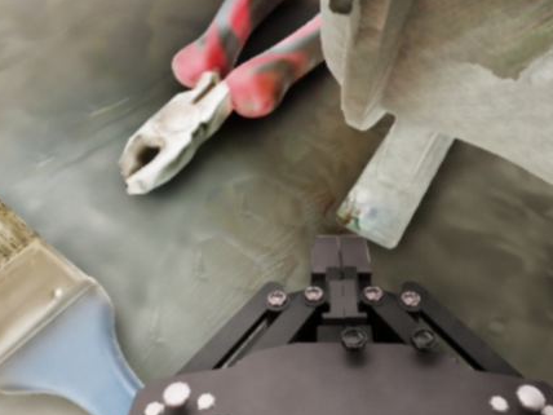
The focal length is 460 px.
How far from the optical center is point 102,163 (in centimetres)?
20.6

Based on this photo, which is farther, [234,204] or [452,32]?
[234,204]

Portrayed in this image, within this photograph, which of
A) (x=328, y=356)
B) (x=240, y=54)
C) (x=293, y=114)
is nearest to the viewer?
(x=328, y=356)

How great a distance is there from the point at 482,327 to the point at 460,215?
0.046m

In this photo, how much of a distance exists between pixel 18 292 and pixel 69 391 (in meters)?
0.039

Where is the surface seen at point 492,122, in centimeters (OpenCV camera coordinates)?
(5.9, -2.3, 12.0)

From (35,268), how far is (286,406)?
0.113 meters

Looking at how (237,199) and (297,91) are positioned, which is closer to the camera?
(237,199)

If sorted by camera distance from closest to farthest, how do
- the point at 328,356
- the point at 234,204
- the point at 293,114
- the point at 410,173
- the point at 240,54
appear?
the point at 328,356, the point at 410,173, the point at 234,204, the point at 293,114, the point at 240,54

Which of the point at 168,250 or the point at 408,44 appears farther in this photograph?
the point at 168,250

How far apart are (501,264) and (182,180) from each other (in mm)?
134

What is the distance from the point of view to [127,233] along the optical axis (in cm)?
18.6

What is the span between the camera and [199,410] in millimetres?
93

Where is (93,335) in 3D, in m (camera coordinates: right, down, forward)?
(-0.059, 0.042, 0.153)

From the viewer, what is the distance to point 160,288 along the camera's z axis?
173mm

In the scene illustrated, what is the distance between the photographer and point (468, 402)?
91mm

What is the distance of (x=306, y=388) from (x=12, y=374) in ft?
0.341

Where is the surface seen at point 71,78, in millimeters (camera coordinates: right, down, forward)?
(-101, -64, 236)

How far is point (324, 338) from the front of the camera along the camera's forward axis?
0.375ft

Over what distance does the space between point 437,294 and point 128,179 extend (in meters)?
0.125

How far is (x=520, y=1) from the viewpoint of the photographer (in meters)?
0.089

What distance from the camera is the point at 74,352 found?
15.1 centimetres

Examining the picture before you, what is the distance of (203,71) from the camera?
21.1cm
